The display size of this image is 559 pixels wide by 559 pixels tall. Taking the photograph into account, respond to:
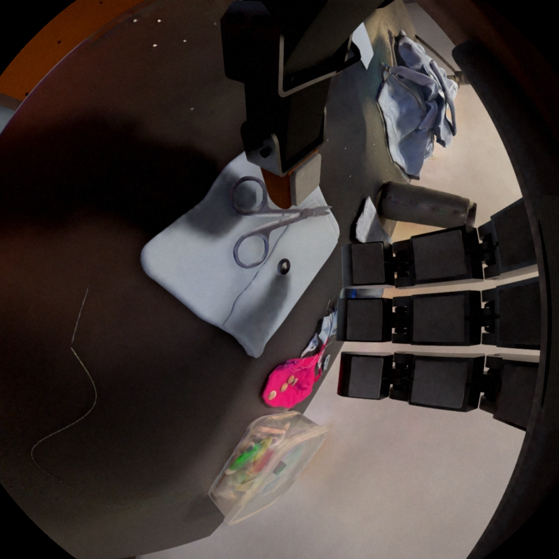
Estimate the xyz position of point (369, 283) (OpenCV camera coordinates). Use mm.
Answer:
(57, 2, 143)

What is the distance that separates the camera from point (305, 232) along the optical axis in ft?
0.61

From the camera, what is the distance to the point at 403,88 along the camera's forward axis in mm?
225

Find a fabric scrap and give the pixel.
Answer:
[369,231]

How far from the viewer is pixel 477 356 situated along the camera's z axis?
0.312 feet

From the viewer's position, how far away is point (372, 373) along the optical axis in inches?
5.09

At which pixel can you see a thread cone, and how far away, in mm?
(438, 203), 223 mm

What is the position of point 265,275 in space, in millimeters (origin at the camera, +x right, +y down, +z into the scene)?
(-10, -3, 163)

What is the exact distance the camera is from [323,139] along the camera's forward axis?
103mm

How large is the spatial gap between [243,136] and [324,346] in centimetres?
22.9

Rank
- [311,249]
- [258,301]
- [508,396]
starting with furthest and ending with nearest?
[311,249]
[258,301]
[508,396]

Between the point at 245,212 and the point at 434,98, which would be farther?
the point at 434,98

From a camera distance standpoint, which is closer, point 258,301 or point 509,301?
point 509,301

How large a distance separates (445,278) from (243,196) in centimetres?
13.0

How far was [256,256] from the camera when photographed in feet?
0.52

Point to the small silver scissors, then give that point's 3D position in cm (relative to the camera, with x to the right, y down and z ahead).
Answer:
(264,205), at (-0.9, -4.7, 14.6)

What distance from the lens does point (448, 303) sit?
0.361ft

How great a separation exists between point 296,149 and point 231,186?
1.90 inches

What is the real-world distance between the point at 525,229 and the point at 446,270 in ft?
0.18

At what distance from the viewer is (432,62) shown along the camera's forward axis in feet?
0.57
